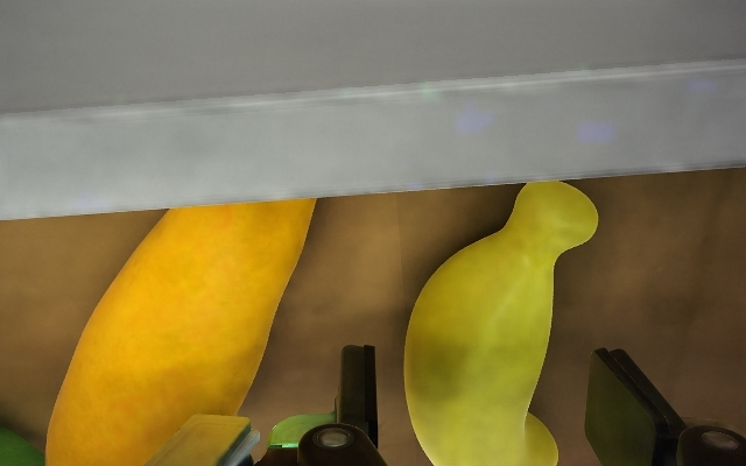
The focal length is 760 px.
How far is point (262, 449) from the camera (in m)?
0.21
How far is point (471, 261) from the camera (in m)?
0.15
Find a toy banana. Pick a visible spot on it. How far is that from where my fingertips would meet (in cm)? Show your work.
Where the fingertips would meet: at (479, 375), depth ≈ 17.1 cm
Toy banana: at (471, 411), depth ≈ 15.8 cm
Ahead = object depth − fingertip depth = 15.8 − 17.1 = -1.3 cm
Right of the fingertips ≈ -0.3 cm
Down from the fingertips ≈ 0.5 cm
Distance = √(ahead² + right² + down²) = √((-1.3)² + (-0.3)² + 0.5²) = 1.4 cm
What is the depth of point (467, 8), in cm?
9.7
